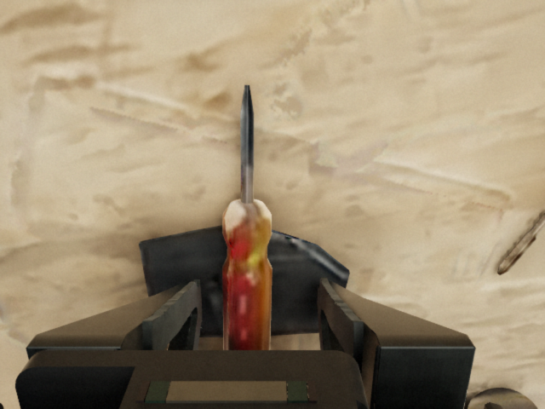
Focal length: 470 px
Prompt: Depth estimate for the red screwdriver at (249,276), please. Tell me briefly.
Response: About 6.5 inches from the camera.

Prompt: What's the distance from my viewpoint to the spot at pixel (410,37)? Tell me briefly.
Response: The depth is 6.2 inches.

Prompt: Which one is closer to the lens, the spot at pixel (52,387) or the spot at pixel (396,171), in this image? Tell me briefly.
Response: The spot at pixel (52,387) is closer to the camera.

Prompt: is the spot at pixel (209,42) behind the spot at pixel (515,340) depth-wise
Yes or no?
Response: no

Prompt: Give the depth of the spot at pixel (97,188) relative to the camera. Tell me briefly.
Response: Its depth is about 6.7 inches.

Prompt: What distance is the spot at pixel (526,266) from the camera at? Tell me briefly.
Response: Roughly 7.5 inches.

